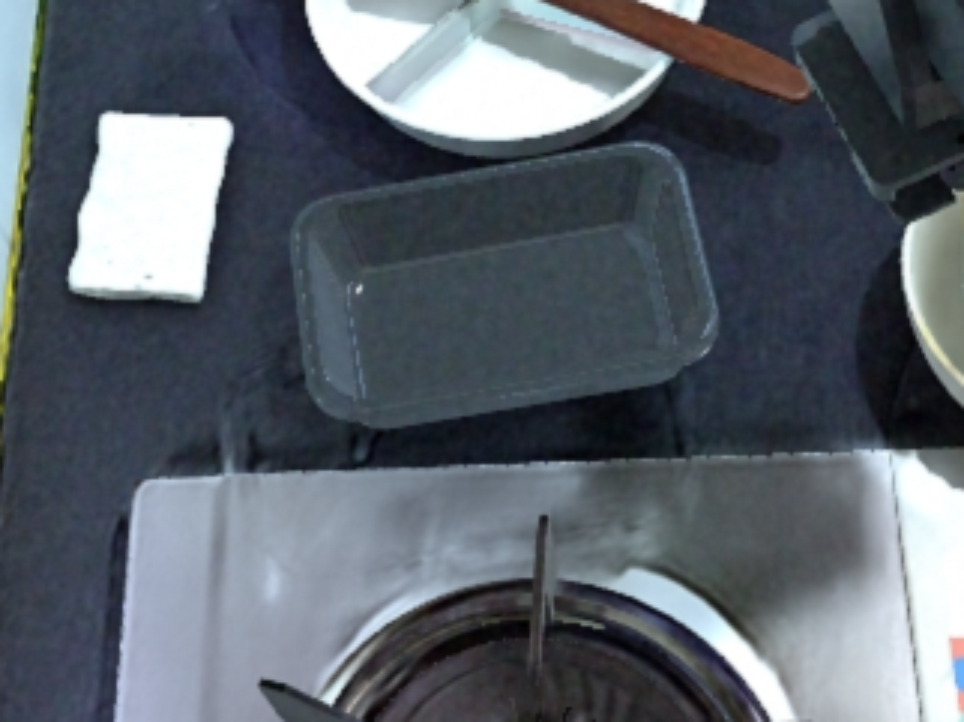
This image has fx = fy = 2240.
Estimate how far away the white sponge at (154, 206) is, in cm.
112.0
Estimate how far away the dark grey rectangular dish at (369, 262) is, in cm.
97.5
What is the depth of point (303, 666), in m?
0.946
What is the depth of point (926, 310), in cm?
96.4
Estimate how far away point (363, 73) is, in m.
1.103
